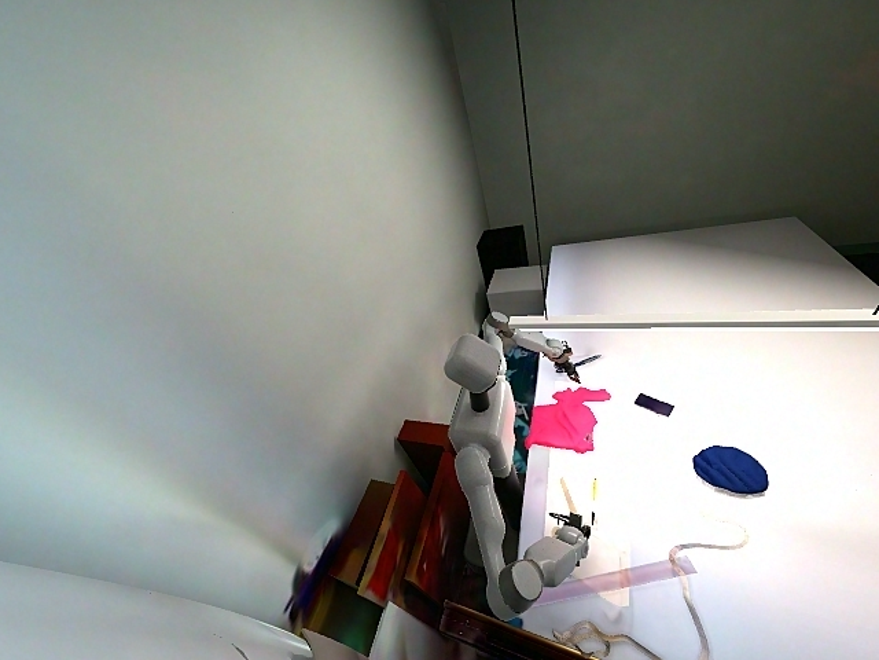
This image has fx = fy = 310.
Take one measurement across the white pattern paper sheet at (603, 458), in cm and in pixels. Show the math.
Physical size: about 92.3 cm
Edge pixels: (595, 574), (609, 383)
Size in pixels = sqrt((609 - 595)^2 + (574 - 383)^2) = 192 px
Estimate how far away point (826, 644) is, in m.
0.916
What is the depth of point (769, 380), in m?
1.538
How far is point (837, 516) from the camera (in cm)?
111.1
